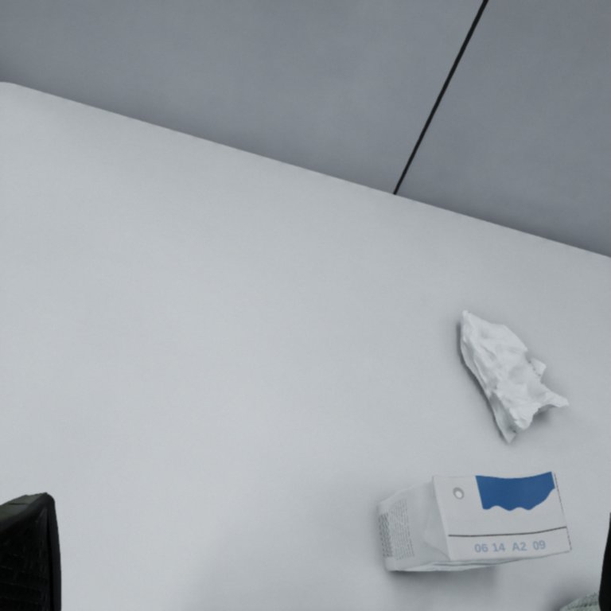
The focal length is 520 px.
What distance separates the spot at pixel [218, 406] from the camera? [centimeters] Approximately 35.8 cm.
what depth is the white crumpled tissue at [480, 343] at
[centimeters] Somewhere near 37.9 cm.
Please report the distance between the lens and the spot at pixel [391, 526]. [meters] I'd estimate 0.306 m.
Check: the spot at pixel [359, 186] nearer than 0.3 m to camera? No.
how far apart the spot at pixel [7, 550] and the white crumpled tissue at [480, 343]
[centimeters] My estimate is 35.2 cm.
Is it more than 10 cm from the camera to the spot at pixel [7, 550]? No.
